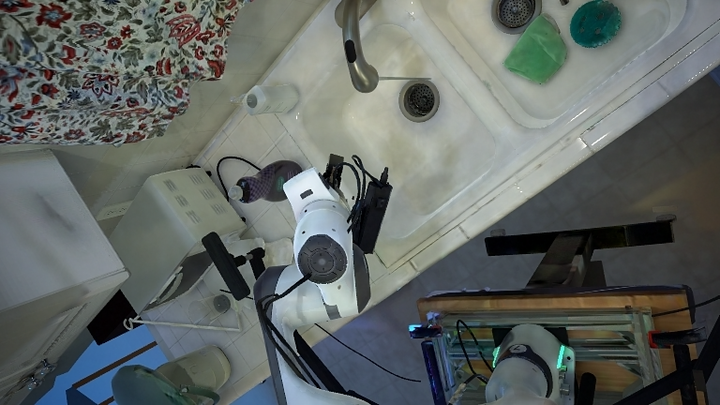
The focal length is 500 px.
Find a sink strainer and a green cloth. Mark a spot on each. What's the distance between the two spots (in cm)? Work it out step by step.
Sink strainer: at (530, 6), depth: about 117.3 cm
Green cloth: at (539, 54), depth: about 115.6 cm
Offset in the image plane: about 11.9 cm
Depth offset = 117.3 - 115.6 = 1.7 cm
Straight-line distance = sqrt(offset in the image plane^2 + depth offset^2) = sqrt(11.9^2 + 1.7^2) = 12.0 cm
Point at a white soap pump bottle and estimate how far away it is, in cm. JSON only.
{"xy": [262, 97], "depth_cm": 115.3}
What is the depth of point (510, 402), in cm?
86.8
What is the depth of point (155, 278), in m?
1.358
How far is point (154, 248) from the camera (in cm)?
133.4
